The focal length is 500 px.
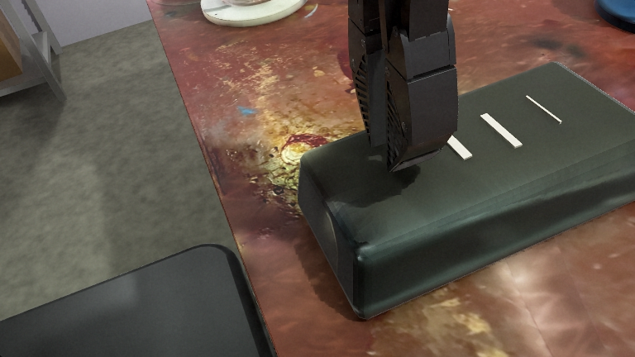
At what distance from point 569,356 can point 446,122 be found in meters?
0.146

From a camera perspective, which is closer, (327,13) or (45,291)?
(327,13)

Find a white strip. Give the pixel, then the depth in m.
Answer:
(453, 140), 0.312 m

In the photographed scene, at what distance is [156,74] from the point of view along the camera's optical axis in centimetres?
195.8

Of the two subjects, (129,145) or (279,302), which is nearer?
(279,302)

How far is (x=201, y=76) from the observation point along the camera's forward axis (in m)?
0.514

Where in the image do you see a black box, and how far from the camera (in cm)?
(348, 187), 29.8 cm

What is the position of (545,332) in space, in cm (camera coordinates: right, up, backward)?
(12.7, -8.6, -27.9)

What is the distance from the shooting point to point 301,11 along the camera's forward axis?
58.6cm

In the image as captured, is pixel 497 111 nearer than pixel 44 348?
Yes

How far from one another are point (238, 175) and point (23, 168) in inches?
60.59

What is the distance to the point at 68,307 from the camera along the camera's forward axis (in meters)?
0.858

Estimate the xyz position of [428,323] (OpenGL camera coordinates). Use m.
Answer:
(0.065, -0.085, -0.292)

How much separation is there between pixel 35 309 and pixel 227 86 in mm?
632

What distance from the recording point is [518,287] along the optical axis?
0.987 feet

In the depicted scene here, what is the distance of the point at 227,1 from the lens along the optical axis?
591 mm

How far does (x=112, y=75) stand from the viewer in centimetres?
199.7

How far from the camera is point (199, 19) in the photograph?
0.606 meters

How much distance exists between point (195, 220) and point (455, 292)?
1163 mm
